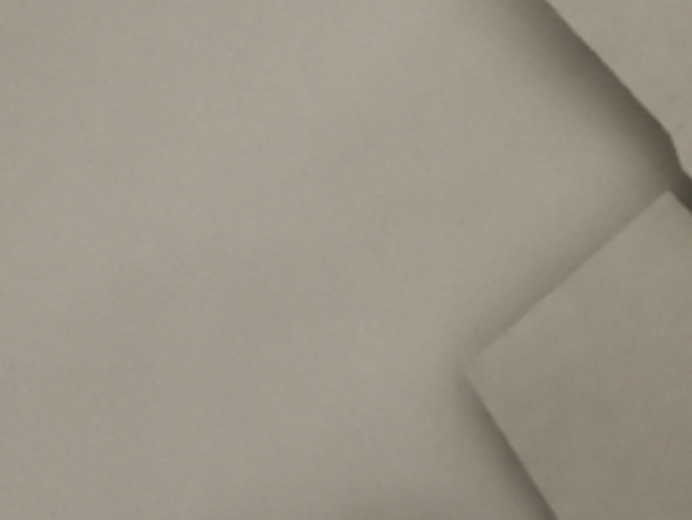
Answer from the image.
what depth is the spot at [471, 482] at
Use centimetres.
roughly 17.1cm

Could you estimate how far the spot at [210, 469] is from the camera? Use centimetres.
roughly 19.1cm

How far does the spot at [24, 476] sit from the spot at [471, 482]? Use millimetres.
roughly 74mm

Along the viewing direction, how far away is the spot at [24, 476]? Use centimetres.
roughly 20.8cm

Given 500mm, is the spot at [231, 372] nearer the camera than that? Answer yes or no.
yes

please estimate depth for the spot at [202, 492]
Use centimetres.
roughly 19.1cm

